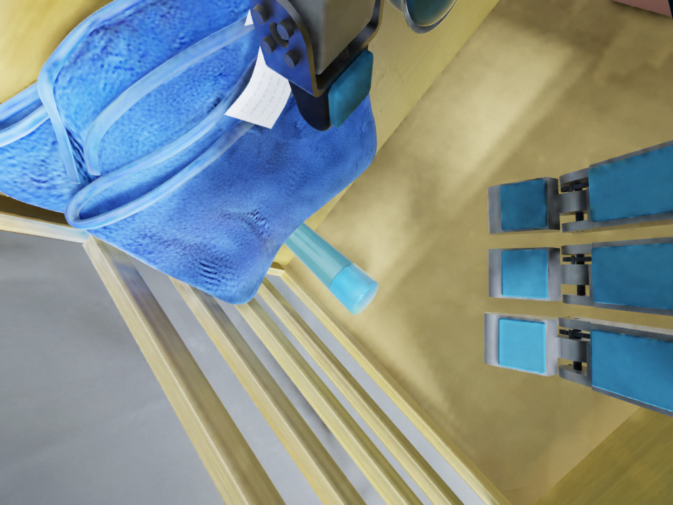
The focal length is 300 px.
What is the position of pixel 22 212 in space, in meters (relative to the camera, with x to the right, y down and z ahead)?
(-0.172, -0.022, 0.165)

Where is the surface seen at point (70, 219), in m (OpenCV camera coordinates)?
(-0.129, -0.016, 0.146)

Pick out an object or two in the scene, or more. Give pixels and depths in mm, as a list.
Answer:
- clear teal bottle [327,267]: 297 mm

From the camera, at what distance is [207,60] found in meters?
0.141

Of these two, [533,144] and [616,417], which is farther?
[533,144]

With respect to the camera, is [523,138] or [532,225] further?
[523,138]

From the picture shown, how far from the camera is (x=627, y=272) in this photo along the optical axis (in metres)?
0.110

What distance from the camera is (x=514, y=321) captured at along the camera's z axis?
0.452 feet

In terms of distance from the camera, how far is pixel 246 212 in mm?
199

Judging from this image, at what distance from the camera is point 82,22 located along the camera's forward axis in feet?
0.418

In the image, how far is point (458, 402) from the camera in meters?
0.320

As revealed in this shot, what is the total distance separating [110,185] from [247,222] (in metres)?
0.076

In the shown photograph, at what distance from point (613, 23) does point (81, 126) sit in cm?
49.0

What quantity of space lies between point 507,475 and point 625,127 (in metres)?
0.365

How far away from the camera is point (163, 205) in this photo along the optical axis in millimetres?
156

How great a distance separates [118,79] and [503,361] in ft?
0.712

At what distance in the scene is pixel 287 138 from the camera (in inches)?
7.40

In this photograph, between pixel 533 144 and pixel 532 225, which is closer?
pixel 532 225
